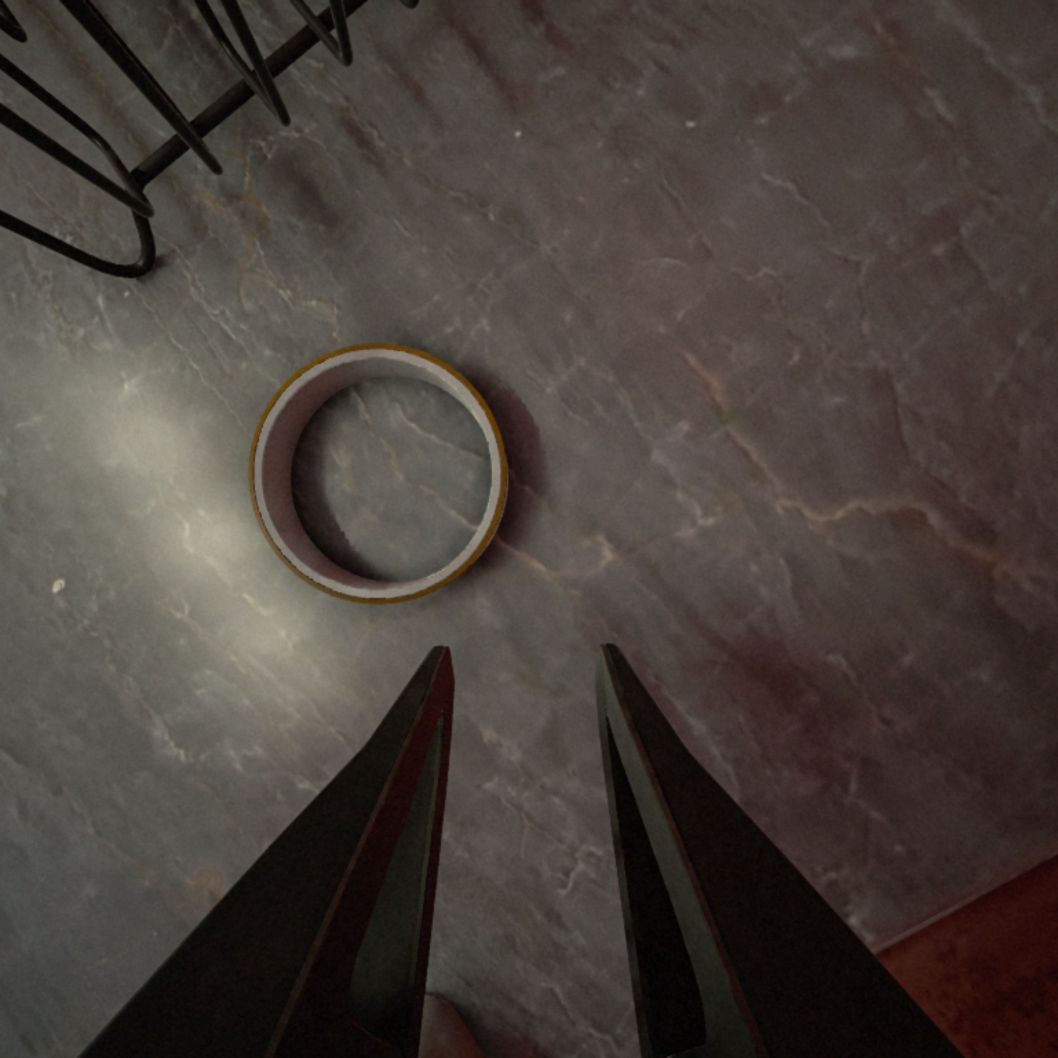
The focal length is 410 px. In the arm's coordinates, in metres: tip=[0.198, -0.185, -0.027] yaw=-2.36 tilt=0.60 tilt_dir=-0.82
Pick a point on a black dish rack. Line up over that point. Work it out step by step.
Black dish rack: pixel (95, 26)
Going straight down, the gripper lands at: (523, 617)
Gap right in the image ~ -0.079 m
Gap up in the image ~ 0.128 m
Image right, in the arm's axes = (cos(yaw), sin(yaw)) = (cos(-2.36), sin(-2.36)) = (-0.710, -0.704)
Image up, in the arm's axes = (-sin(yaw), cos(yaw)) = (0.704, -0.710)
Move = gap right * image right + gap up * image up = -0.079 * (-0.710, -0.704) + 0.128 * (0.704, -0.710) = (0.146, -0.035) m
New position = tip + move = (0.198, -0.185) + (0.146, -0.035) = (0.344, -0.220) m
Distance to move = sqrt(0.146**2 + (-0.035)**2) = 0.150 m
Lined up before moving (within 0.02 m)? 0.150 >= 0.02, so no
